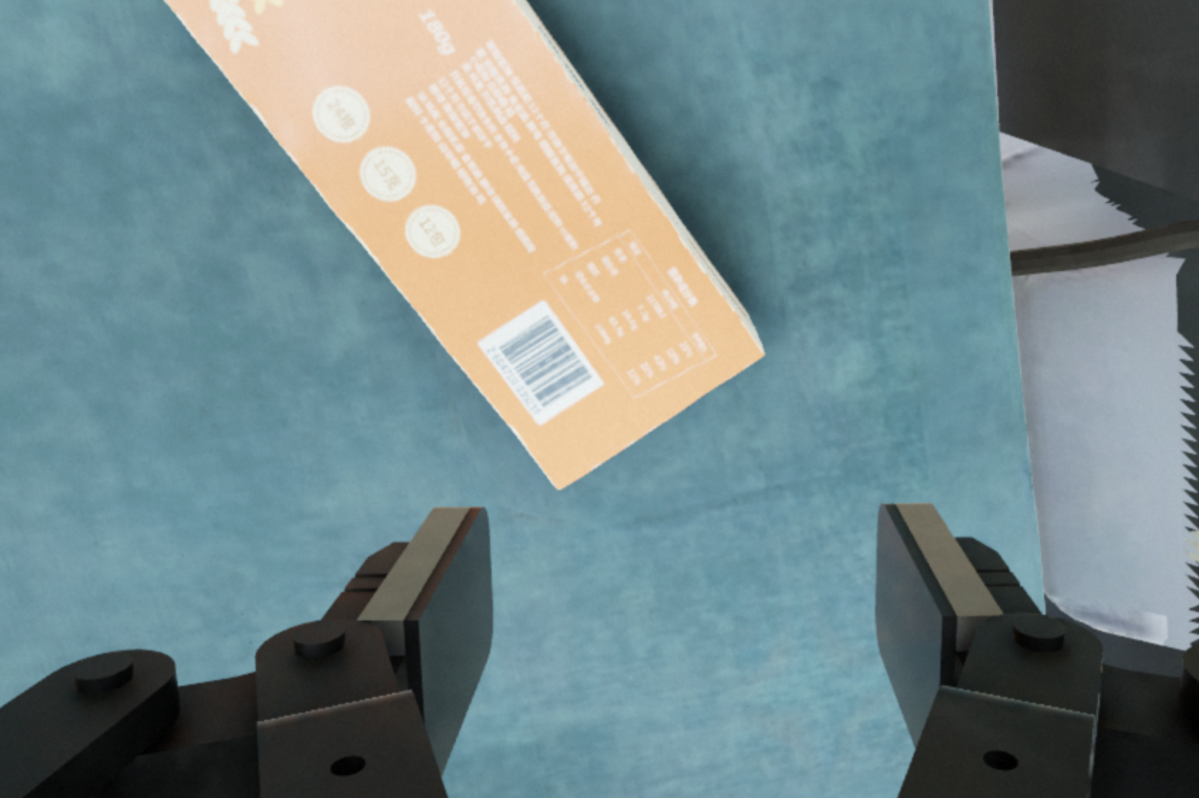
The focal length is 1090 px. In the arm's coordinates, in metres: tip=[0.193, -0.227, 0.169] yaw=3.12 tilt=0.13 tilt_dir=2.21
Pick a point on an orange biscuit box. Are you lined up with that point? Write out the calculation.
Orange biscuit box: at (355, 48)
Going straight down, the gripper lands at: (635, 238)
Offset right in the picture ≈ -0.085 m
Offset up in the picture ≈ 0.061 m
Picture right, in the arm's axes = (cos(yaw), sin(yaw)) = (cos(3.12), sin(3.12)) = (-1.000, 0.022)
Picture up, in the arm's axes = (-sin(yaw), cos(yaw)) = (-0.022, -1.000)
Move = offset right × picture right + offset up × picture up = -0.085 × (-1.000, 0.022) + 0.061 × (-0.022, -1.000) = (0.084, -0.063) m
New position = tip + move = (0.193, -0.227) + (0.084, -0.063) = (0.277, -0.290) m
Distance to move = √(0.084² + (-0.063)²) = 0.105 m
Lined up (within 0.02 m)? 0.105 ≥ 0.02, so no
